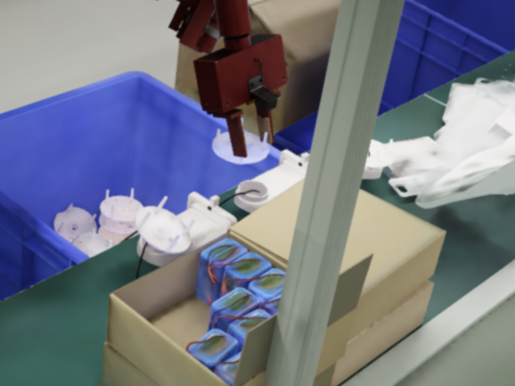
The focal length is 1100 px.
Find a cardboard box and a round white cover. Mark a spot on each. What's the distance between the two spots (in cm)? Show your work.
Cardboard box: pixel (358, 357), depth: about 142.6 cm
Round white cover: pixel (170, 227), depth: about 153.5 cm
Difference across the image: about 30.3 cm
Depth difference = 153.5 - 142.6 = 10.9 cm
Straight-line distance = sqrt(difference across the image^2 + depth difference^2) = sqrt(30.3^2 + 10.9^2) = 32.2 cm
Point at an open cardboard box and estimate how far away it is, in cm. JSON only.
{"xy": [163, 309], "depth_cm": 137.5}
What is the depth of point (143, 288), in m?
1.318
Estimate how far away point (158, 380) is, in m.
1.267
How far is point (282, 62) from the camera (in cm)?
160.6
